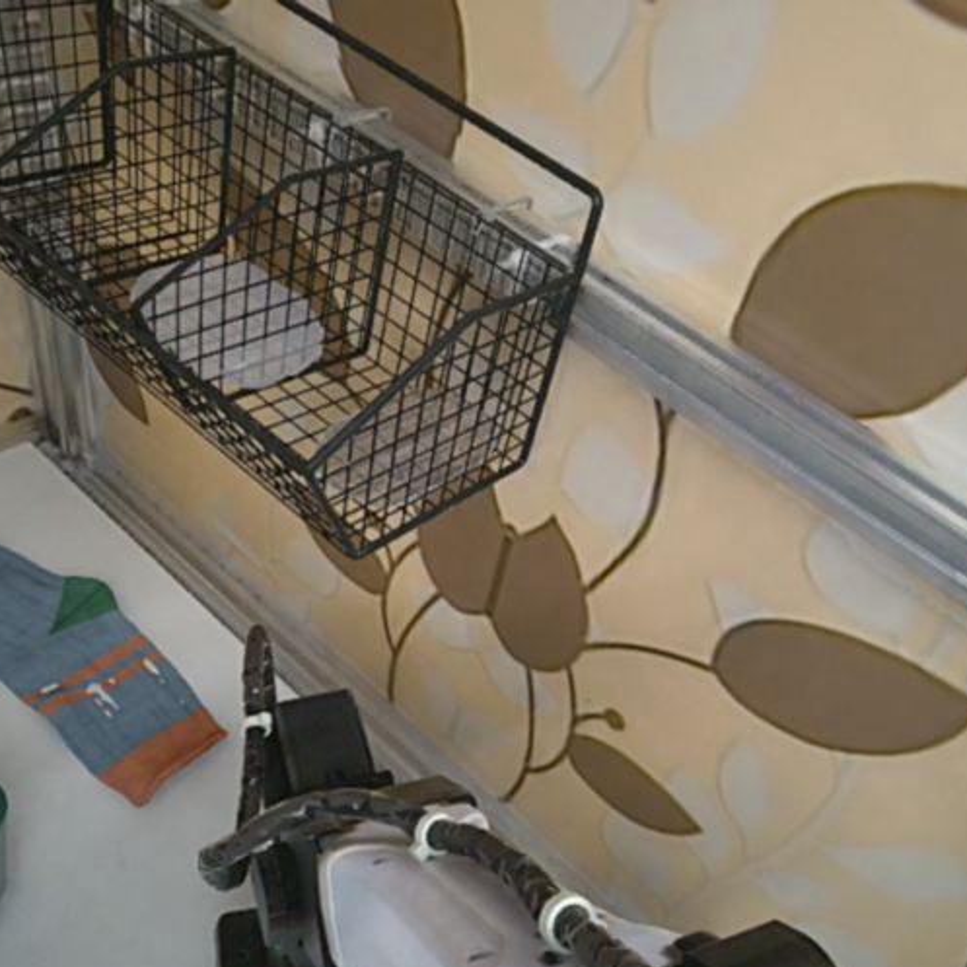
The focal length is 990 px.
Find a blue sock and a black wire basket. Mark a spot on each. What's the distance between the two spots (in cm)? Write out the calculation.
Blue sock: pixel (137, 740), depth ~ 69.5 cm
Black wire basket: pixel (343, 436), depth ~ 39.0 cm
Offset in the image plane ~ 28.2 cm
Depth offset = 69.5 - 39.0 = 30.5 cm
Distance = sqrt(offset in the image plane**2 + depth offset**2) = sqrt(28.2**2 + 30.5**2) = 41.5 cm
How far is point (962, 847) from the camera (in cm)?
51.8
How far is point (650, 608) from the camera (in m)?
0.583
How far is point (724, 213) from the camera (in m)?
0.432
